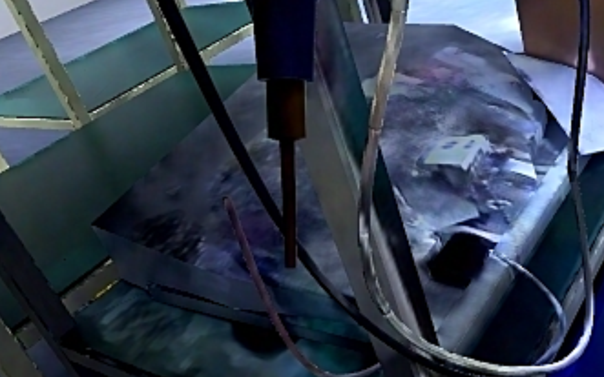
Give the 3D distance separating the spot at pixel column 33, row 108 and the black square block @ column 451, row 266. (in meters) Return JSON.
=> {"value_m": 1.094}
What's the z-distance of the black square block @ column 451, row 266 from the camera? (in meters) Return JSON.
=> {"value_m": 0.513}
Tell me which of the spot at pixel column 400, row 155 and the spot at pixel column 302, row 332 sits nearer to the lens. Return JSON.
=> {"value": "spot at pixel column 302, row 332"}
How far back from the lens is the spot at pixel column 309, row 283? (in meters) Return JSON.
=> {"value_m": 0.509}
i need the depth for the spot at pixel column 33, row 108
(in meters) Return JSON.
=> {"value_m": 1.383}
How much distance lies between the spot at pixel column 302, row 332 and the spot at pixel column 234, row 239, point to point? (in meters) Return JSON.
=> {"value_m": 0.107}
